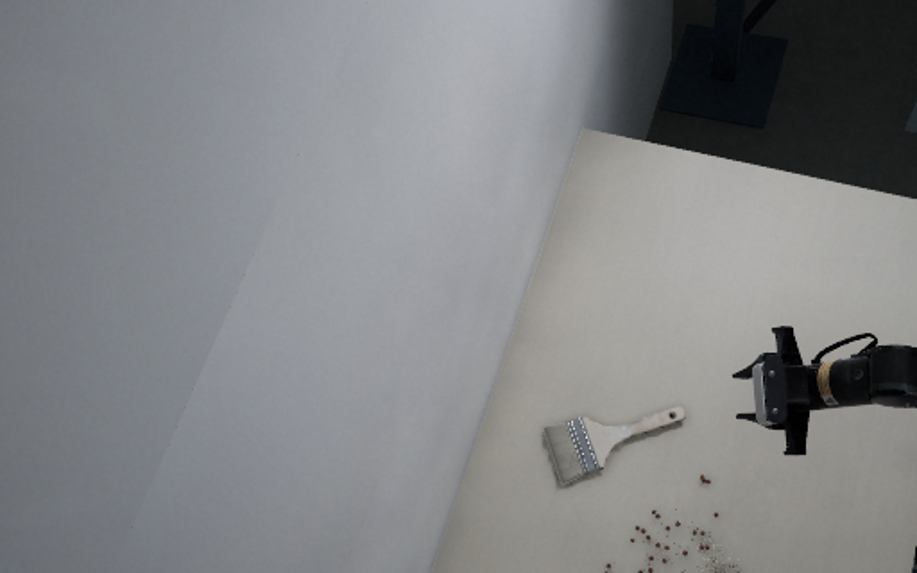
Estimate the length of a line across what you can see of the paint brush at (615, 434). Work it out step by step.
Physical span ≈ 23.5 cm
Edge pixels: (551, 456), (685, 411)
Span in pixels = √((685 − 551)² + (456 − 411)²) = 141 px
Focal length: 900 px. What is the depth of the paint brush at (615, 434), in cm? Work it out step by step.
Distance from the camera = focal length × physical span / span in pixels = 900 × 23.5 / 141 = 150.0 cm
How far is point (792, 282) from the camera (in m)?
1.546
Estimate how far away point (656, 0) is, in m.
2.168
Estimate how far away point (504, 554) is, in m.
1.472
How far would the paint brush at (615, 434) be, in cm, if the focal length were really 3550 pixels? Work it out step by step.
Distance from the camera = focal length × physical span / span in pixels = 3550 × 23.5 / 141 = 591.7 cm
